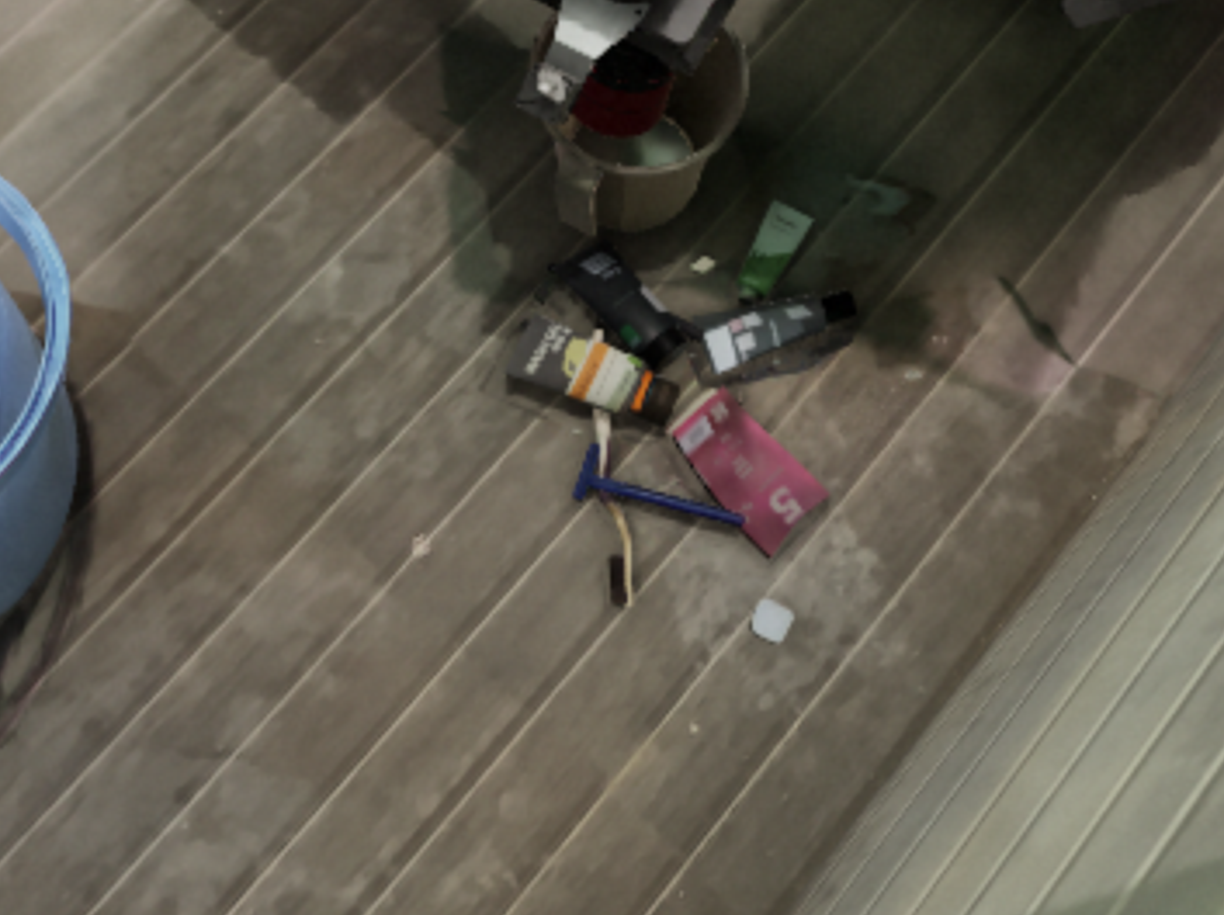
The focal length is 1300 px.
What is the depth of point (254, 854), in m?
0.820
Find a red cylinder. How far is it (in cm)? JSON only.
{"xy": [615, 116], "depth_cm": 81.4}
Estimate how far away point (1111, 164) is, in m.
0.962
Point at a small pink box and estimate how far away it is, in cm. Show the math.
Location: (754, 483)
Edges: (690, 405), (793, 524)
Size in the image = sqrt((793 - 690)**2 + (524 - 405)**2) = 157 px
Real size ~ 10.6 cm
Distance from the camera = focal length * real size / size in the image = 1300 * 10.6 / 157 = 87.8 cm
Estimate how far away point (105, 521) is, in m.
0.897
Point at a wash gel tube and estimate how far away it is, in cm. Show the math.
Location: (542, 351)
Edges: (520, 343), (637, 393)
Size in the image = sqrt((637 - 520)**2 + (393 - 343)**2) = 127 px
Real size ~ 8.8 cm
Distance from the camera = focal length * real size / size in the image = 1300 * 8.8 / 127 = 90.1 cm
